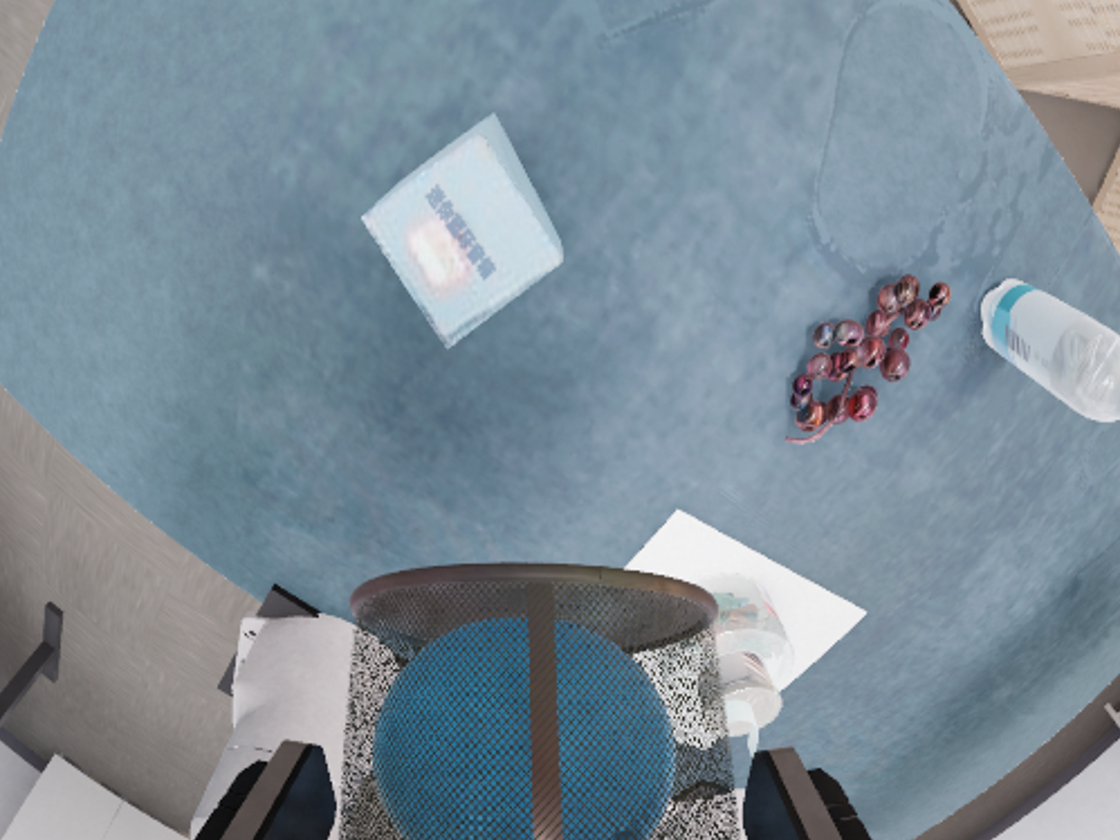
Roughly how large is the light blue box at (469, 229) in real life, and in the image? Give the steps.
Real size ≈ 8.1 cm
Endpoints: (422, 163), (517, 296)
Size in pixels = sqrt((517 - 422)^2 + (296 - 163)^2) = 163 px
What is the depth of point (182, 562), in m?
1.378
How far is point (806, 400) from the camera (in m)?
0.374
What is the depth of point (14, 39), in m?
0.895
